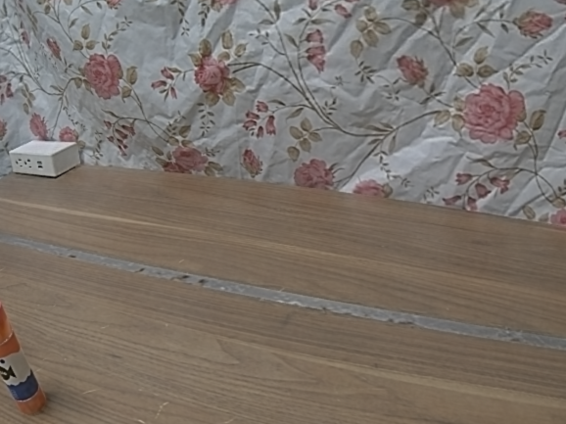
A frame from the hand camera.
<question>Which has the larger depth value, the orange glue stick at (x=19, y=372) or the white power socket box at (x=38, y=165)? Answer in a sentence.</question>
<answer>The white power socket box is further.</answer>
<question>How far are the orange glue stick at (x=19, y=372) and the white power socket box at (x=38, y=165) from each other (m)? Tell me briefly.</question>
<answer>Roughly 0.61 m in a straight line.</answer>
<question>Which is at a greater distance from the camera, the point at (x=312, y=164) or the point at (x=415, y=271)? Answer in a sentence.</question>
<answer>The point at (x=312, y=164) is further.</answer>
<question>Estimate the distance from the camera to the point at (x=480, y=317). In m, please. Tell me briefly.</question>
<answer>About 0.45 m.</answer>
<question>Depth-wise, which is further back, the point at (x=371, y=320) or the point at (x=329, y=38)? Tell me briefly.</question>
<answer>the point at (x=329, y=38)</answer>
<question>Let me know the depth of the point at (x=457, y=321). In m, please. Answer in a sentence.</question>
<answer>The point at (x=457, y=321) sits about 0.44 m away.</answer>
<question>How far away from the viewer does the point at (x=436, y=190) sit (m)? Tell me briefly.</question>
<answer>Roughly 0.67 m from the viewpoint.</answer>
